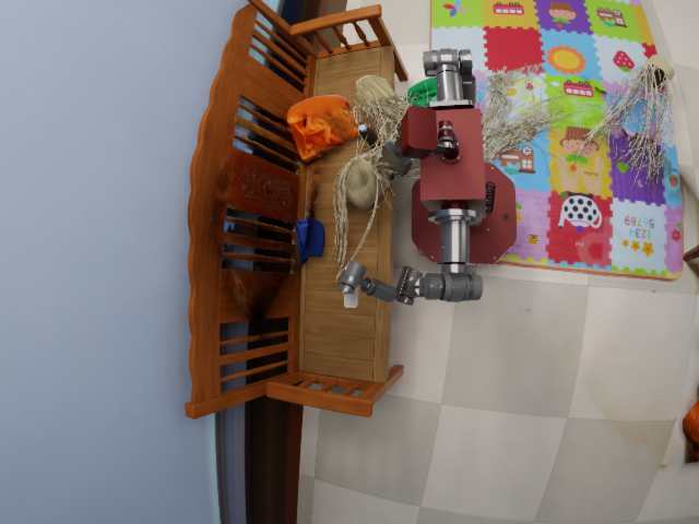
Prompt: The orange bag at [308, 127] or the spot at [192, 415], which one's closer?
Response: The spot at [192, 415]

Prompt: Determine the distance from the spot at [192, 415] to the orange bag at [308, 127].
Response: 1.47 m

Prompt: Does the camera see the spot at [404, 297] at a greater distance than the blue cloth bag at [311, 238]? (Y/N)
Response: N

